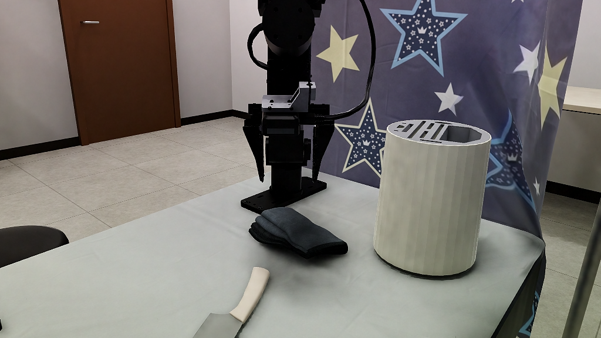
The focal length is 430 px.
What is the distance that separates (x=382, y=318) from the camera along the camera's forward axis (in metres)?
0.53

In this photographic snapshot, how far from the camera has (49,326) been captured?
50.7 cm

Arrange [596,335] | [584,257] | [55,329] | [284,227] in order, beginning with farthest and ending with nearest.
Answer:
[596,335] > [584,257] > [284,227] > [55,329]

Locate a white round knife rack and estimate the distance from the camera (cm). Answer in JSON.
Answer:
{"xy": [432, 219], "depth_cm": 58.8}

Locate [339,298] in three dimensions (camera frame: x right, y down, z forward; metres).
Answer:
(0.052, 0.173, 0.570)

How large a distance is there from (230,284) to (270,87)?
0.903ft

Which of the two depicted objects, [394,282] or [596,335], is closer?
[394,282]

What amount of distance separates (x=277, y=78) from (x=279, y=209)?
285 millimetres

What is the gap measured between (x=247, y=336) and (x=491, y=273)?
0.37 m

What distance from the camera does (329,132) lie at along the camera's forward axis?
0.54 metres

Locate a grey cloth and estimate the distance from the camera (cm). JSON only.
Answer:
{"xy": [292, 231], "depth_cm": 68.2}

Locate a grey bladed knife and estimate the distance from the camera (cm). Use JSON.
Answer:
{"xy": [230, 328], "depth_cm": 50.1}

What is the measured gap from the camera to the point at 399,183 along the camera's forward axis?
60.1 cm

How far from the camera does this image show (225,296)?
570mm

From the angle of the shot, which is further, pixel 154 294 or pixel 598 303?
pixel 598 303

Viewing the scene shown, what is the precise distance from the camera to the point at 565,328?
0.81 metres

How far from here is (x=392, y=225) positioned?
624mm

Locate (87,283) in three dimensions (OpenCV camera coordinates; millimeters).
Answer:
(-292, 158, 589)

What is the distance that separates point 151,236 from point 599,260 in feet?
2.53

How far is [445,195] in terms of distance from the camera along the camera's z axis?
57.6cm
